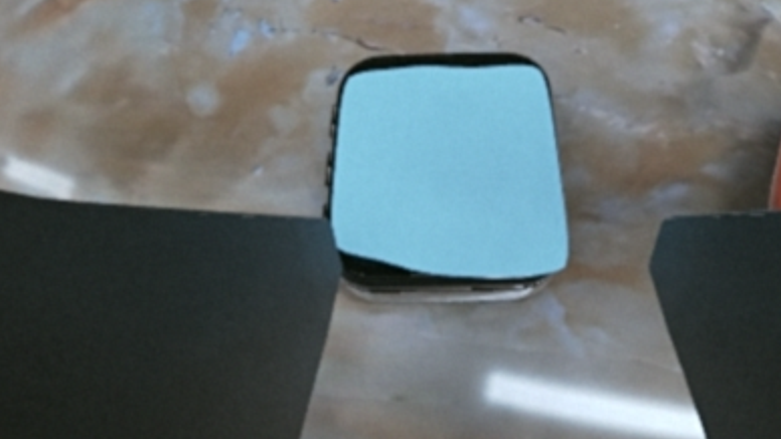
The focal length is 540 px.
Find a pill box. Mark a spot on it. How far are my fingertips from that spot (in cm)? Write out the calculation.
Where the fingertips would meet: at (498, 243), depth ≈ 8.7 cm
Pill box: at (472, 196), depth ≈ 14.3 cm
Ahead = object depth - fingertip depth = 14.3 - 8.7 = 5.6 cm
Right of the fingertips ≈ -0.4 cm
Down from the fingertips ≈ -0.7 cm
Total distance = √(ahead² + right² + down²) = √(5.6² + (-0.4)² + (-0.7)²) = 5.7 cm
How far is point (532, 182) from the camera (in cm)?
14.5
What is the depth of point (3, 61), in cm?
19.6
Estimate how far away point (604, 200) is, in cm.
16.8
